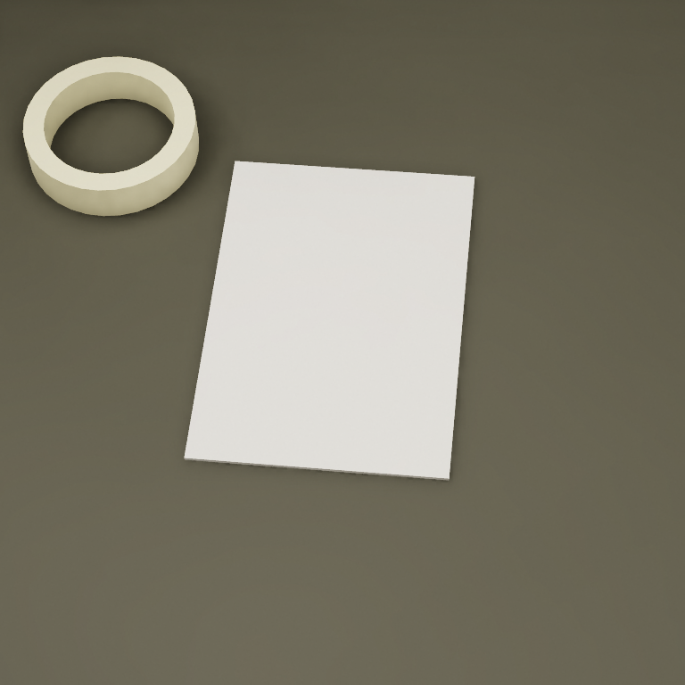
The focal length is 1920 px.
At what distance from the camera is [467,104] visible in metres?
1.144

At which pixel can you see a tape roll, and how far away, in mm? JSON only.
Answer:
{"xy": [56, 103], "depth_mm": 1127}

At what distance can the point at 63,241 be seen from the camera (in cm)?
109.7

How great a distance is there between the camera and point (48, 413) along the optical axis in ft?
3.394

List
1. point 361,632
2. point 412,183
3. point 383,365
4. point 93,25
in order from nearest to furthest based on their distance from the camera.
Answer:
point 361,632
point 383,365
point 412,183
point 93,25

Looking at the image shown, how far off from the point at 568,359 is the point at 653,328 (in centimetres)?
5.1

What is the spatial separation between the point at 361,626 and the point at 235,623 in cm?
6.3

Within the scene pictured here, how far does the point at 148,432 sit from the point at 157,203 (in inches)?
6.02

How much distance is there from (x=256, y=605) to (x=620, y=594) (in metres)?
0.183

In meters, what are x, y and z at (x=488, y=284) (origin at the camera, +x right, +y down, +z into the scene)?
(0.081, -0.032, 1.072)

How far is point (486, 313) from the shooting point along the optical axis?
1062mm

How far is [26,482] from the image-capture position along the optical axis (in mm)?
1012

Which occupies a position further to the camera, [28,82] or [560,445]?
[28,82]

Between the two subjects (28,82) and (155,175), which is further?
(28,82)

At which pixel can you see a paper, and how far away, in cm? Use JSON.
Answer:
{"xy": [347, 365], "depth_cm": 104.3}

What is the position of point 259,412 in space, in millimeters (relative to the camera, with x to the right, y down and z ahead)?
(-44, 37, 1028)

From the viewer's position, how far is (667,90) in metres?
1.146

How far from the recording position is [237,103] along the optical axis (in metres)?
1.149

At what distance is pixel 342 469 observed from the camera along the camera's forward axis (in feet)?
3.305
